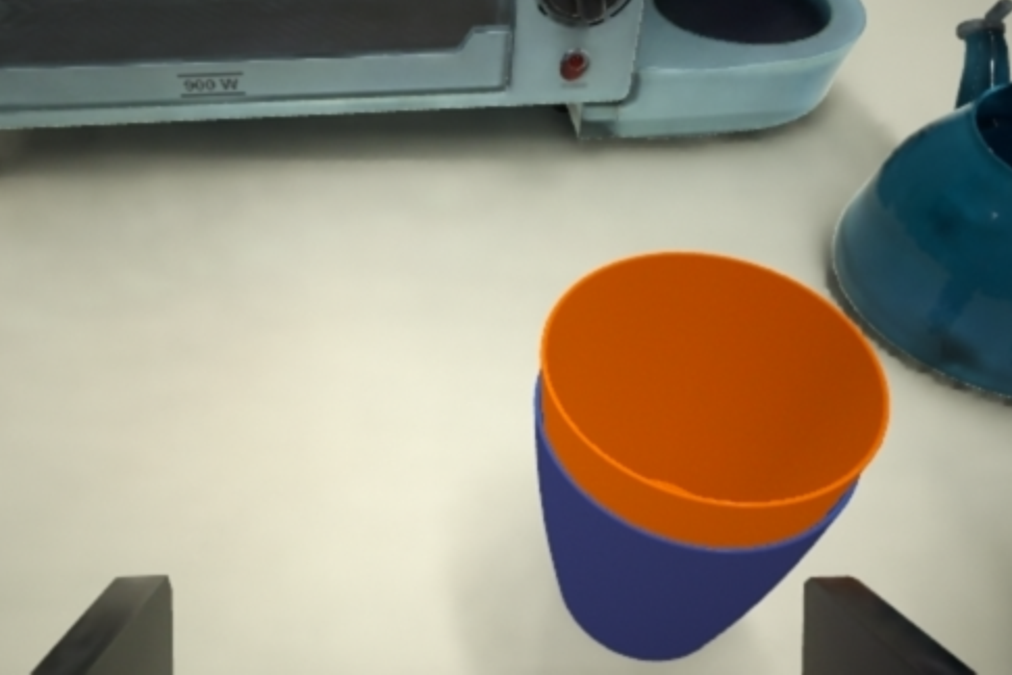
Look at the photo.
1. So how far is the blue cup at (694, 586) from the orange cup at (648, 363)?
About 6.9cm.
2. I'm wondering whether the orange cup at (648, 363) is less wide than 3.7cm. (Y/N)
N.
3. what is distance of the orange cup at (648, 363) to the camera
About 26.7cm.
